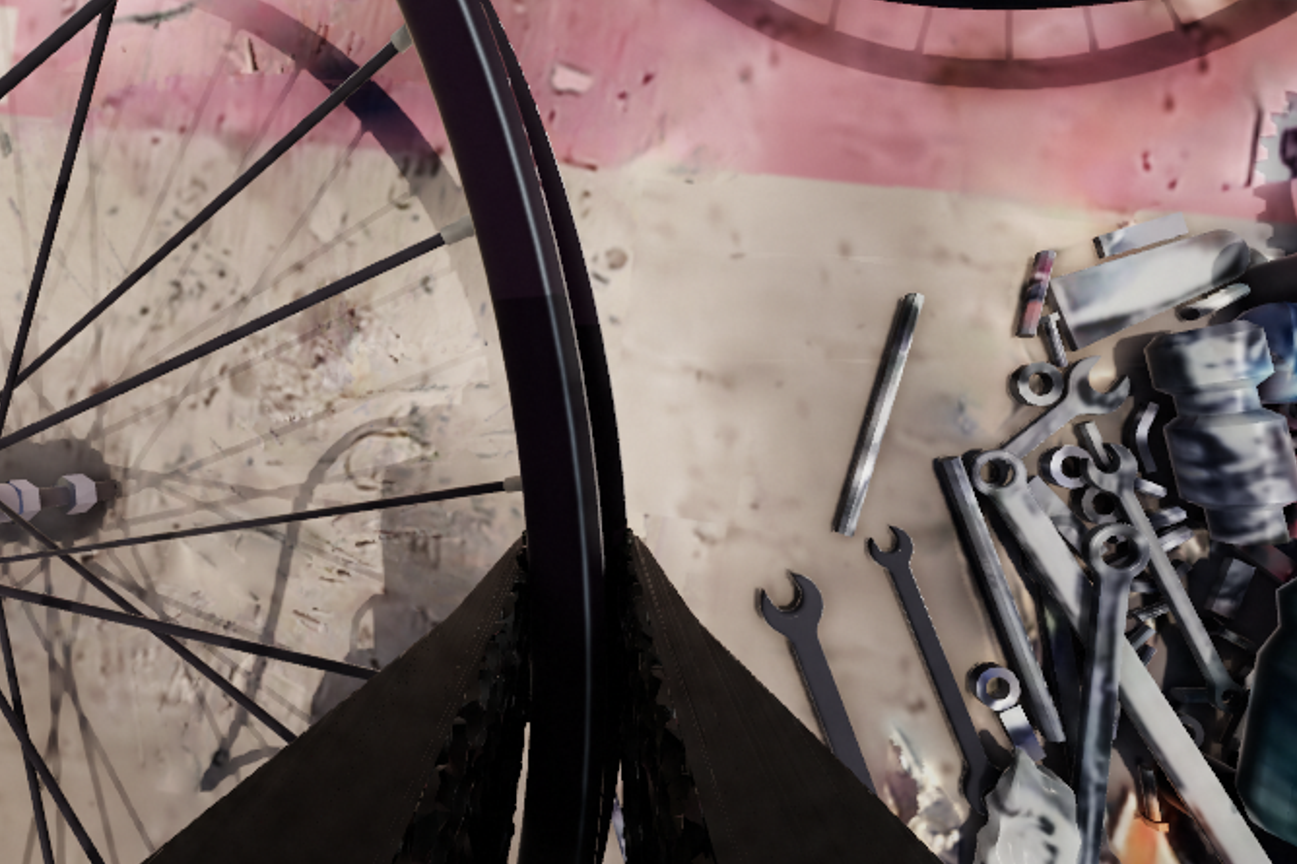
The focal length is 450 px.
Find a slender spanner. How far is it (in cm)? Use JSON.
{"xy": [1119, 484], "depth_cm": 20.9}
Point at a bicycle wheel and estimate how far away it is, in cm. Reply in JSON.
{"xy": [478, 98], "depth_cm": 7.2}
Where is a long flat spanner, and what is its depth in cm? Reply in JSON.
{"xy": [1210, 820], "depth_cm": 19.5}
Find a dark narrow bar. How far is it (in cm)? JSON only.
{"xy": [1053, 628], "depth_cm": 21.4}
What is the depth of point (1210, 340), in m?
0.192
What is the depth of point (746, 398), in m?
0.227
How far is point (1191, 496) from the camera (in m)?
0.205
